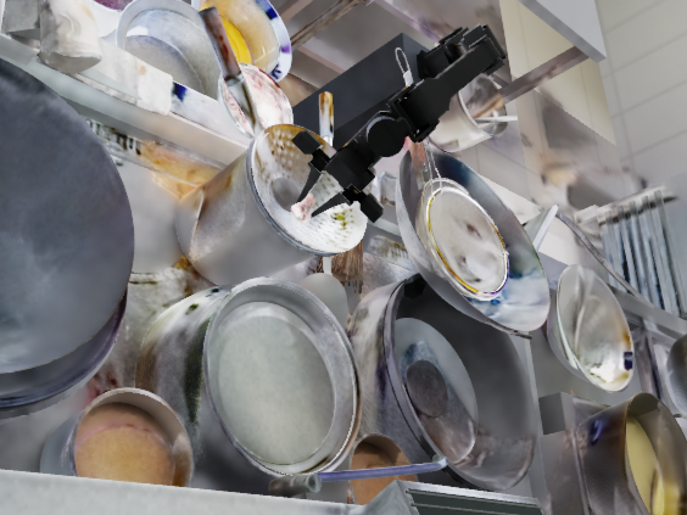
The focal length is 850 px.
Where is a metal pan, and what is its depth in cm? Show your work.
Position in the image: (602, 325)
Endpoints: (560, 276), (618, 393)
Span in pixels = sqrt((618 - 560)**2 + (393 - 276)**2) = 131 px
Real span ~ 33.7 cm
Depth = focal length * real span / span in pixels = 850 * 33.7 / 131 = 218.7 cm
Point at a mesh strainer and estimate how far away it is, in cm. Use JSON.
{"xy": [475, 257], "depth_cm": 180.8}
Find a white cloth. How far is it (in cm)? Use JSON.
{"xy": [128, 70], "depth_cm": 140.8}
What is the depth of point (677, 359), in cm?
262.7
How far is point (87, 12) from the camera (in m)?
1.328
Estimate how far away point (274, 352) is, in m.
1.334
